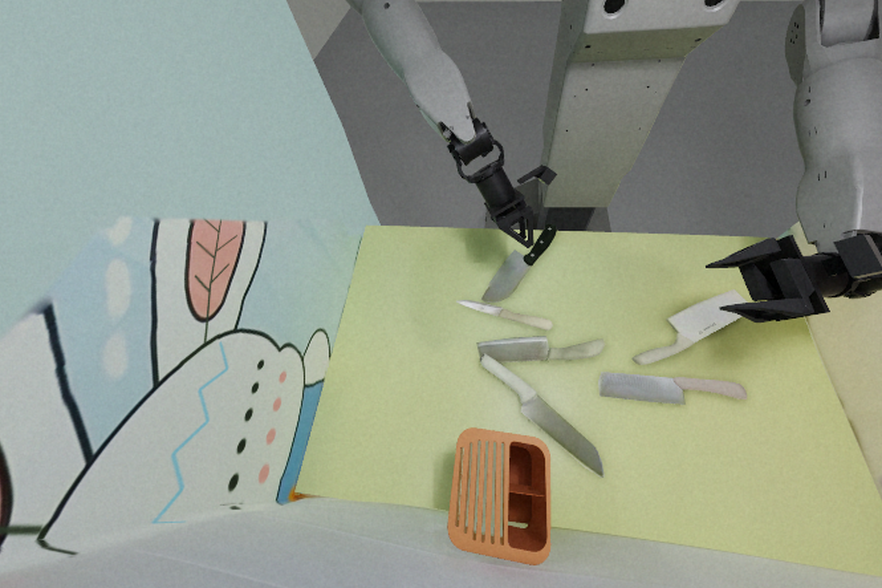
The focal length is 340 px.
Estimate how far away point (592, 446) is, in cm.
65.1
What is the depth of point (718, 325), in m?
0.733
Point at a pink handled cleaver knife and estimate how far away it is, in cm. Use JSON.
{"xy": [651, 390], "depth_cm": 68.5}
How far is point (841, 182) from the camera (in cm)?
48.0
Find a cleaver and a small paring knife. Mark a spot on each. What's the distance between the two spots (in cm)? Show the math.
Cleaver: pixel (524, 349), depth ~ 75.1 cm
Small paring knife: pixel (547, 325), depth ~ 76.8 cm
Gap across the image ~ 7.3 cm
Depth gap = 76.8 - 75.1 = 1.7 cm
Total distance = sqrt(gap across the image**2 + depth gap**2) = sqrt(7.3**2 + 1.7**2) = 7.5 cm
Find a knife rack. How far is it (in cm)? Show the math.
Position in the image: (480, 479)
Edge pixels: (451, 490), (550, 501)
Span in pixels = sqrt((550 - 451)**2 + (501 - 490)**2) = 100 px
True span ~ 13.5 cm
Depth = focal length * true span / span in pixels = 340 * 13.5 / 100 = 45.9 cm
